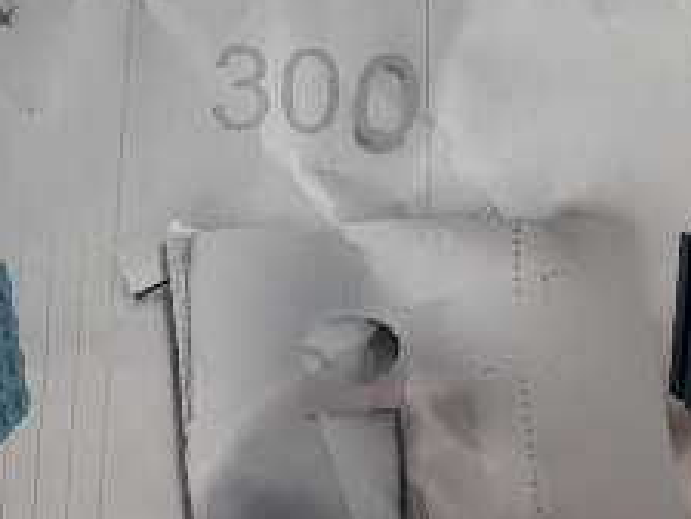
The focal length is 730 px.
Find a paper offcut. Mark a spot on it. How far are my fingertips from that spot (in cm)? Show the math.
Where the fingertips would meet: at (342, 294), depth ≈ 11.0 cm
Paper offcut: at (550, 344), depth ≈ 22.5 cm
Forward = object depth - fingertip depth = 22.5 - 11.0 = 11.5 cm
Right of the fingertips ≈ 6.9 cm
Down from the fingertips ≈ 2.1 cm
Straight-line distance = sqrt(forward^2 + right^2 + down^2) = sqrt(11.5^2 + 6.9^2 + 2.1^2) = 13.6 cm
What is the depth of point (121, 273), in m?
0.233
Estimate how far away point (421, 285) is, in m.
0.229
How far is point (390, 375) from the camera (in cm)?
22.4
